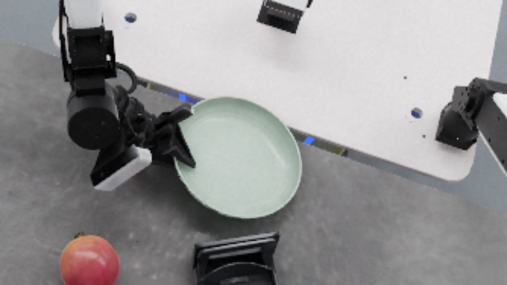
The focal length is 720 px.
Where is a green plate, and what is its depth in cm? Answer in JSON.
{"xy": [249, 138], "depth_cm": 107.1}
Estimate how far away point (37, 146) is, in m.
1.043
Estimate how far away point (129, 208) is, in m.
1.024
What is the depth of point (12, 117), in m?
1.055
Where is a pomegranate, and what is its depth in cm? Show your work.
Pixel: (100, 267)
Endpoints: (60, 258), (118, 273)
Apparent span = √((118 − 60)² + (273 − 258)²) = 60 px
True span ≈ 7.7 cm
Distance from the camera = focal length × true span ÷ apparent span = 720 × 7.7 ÷ 60 = 92.4 cm
